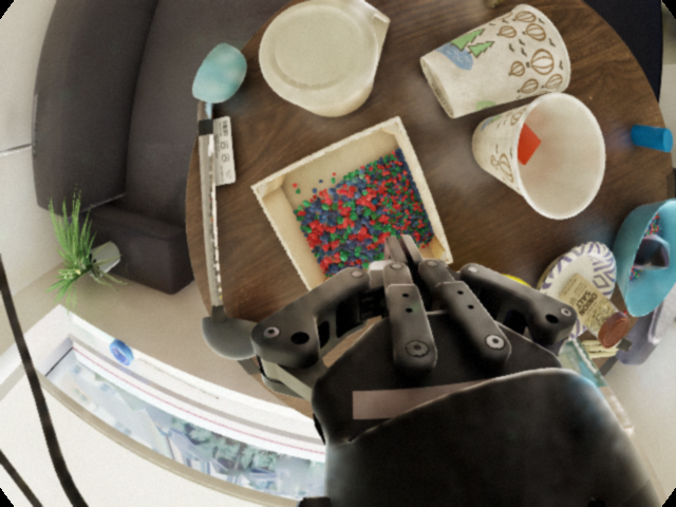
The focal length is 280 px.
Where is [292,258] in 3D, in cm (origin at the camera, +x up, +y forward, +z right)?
(-0.4, 24.7, -4.0)

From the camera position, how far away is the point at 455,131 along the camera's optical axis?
245 mm

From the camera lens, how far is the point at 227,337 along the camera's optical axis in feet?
0.94

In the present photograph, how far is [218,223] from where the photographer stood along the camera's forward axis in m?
0.31

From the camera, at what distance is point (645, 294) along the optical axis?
244mm

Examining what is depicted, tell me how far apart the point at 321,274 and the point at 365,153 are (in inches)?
5.19

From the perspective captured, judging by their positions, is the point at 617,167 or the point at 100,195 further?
the point at 100,195

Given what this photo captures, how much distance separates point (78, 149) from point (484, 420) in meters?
1.17

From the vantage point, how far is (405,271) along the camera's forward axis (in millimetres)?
121

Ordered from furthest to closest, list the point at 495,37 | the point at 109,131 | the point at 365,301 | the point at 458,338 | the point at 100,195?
the point at 100,195 > the point at 109,131 > the point at 495,37 > the point at 365,301 > the point at 458,338

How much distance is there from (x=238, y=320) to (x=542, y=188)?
32.9 centimetres

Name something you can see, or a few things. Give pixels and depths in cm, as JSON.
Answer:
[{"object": "teal scoop", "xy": [211, 76], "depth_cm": 19.2}, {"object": "dark grey ladle", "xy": [212, 163], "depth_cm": 26.5}, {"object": "wooden box", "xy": [325, 164], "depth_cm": 26.7}, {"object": "cream pitcher", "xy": [340, 76], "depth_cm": 15.0}, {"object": "paper cup", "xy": [520, 56], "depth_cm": 14.7}, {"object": "gravel", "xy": [332, 257], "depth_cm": 29.7}]

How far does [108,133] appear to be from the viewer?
29.53 inches

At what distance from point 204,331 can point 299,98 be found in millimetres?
266

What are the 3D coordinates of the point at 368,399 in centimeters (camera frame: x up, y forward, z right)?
(-3.8, 6.6, 0.8)

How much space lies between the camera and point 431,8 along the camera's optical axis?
0.20 meters

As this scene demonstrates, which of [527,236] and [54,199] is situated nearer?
[527,236]

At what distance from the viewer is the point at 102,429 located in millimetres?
487
